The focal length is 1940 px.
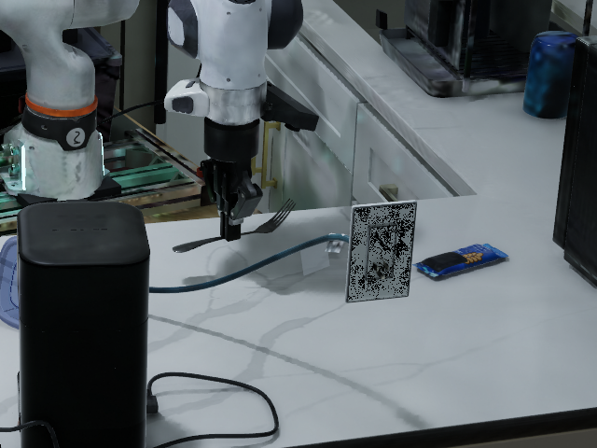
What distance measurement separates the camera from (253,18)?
247.4 cm

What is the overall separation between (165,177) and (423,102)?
0.468 metres

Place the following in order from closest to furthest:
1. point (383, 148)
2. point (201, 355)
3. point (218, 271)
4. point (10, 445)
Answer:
1. point (10, 445)
2. point (201, 355)
3. point (218, 271)
4. point (383, 148)

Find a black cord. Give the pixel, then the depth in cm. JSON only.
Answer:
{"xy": [153, 409], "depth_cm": 229.5}

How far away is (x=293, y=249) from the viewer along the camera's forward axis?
2357 millimetres

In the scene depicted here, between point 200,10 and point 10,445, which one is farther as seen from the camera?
point 200,10

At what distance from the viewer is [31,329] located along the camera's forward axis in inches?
83.42

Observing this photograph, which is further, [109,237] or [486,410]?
[486,410]

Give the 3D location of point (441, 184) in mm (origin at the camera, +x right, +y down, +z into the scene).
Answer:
(232, -64, 3141)

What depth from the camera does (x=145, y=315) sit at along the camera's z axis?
7.025ft

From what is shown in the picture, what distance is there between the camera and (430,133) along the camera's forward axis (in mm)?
3169

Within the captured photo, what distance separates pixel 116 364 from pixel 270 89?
2.016 ft

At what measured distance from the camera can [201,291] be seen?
2602mm

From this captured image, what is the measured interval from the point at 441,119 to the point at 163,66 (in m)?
0.622

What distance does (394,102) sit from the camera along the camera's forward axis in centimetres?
329.2

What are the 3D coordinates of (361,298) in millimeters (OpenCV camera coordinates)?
(72, 84, 2204)

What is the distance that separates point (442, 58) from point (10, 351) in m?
1.288

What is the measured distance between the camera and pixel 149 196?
3.272 meters
